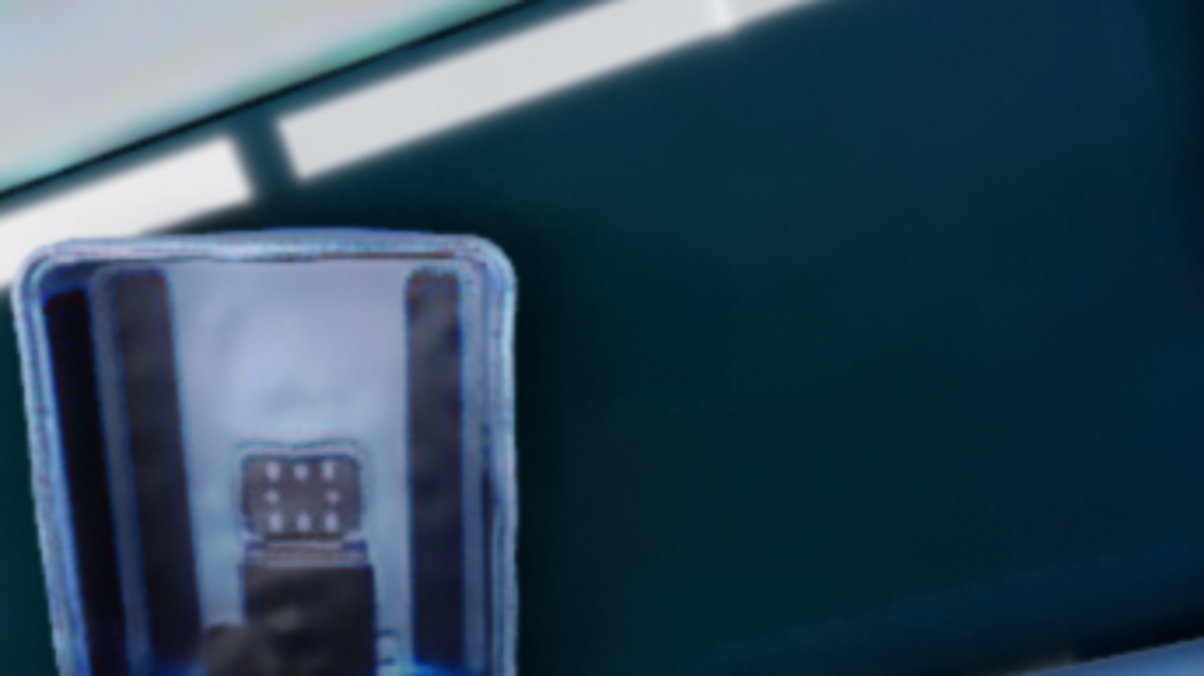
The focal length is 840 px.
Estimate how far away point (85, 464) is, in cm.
11.9
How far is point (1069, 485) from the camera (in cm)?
13.0
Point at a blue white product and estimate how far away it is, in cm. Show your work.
Pixel: (257, 432)
Edge pixels: (45, 563), (513, 563)
Size in the image = 513 - 45 = 468 px
Real size ≈ 6.4 cm
Distance = focal length · real size / size in the image = 840 · 6.4 / 468 = 11.5 cm
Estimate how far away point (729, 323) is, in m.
0.125
